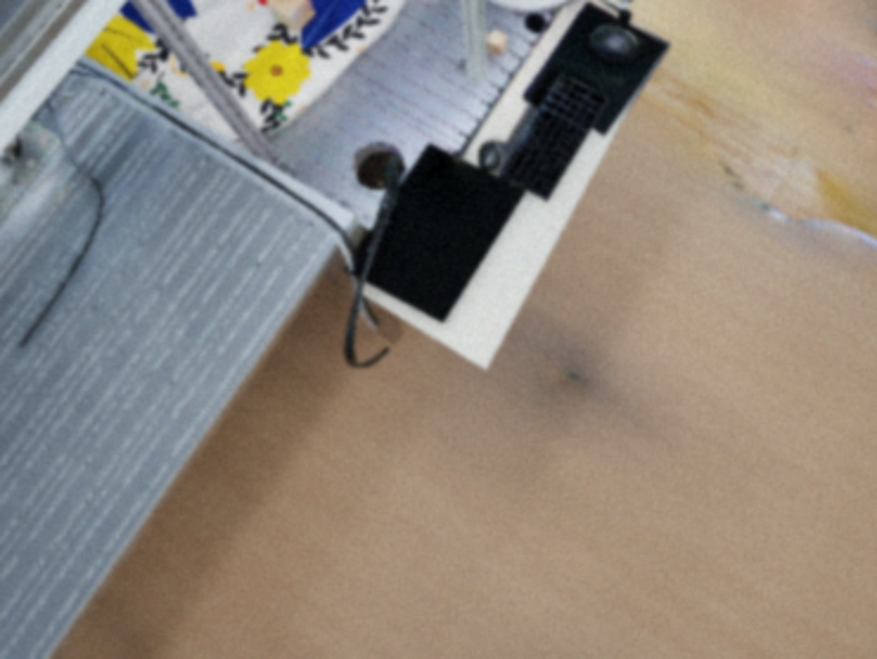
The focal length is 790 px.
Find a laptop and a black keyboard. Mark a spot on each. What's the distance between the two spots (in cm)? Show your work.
Laptop: pixel (475, 202), depth ≈ 148.2 cm
Black keyboard: pixel (529, 157), depth ≈ 150.4 cm
Gap in the image plane ≈ 13.6 cm
Depth gap = 150.4 − 148.2 = 2.2 cm
Straight-line distance = √(gap in the image plane² + depth gap²) = √(13.6² + 2.2²) = 13.8 cm
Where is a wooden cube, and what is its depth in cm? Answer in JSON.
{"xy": [285, 8], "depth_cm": 154.2}
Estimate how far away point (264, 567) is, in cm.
207.4
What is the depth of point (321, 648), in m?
2.024
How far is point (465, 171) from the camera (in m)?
1.497
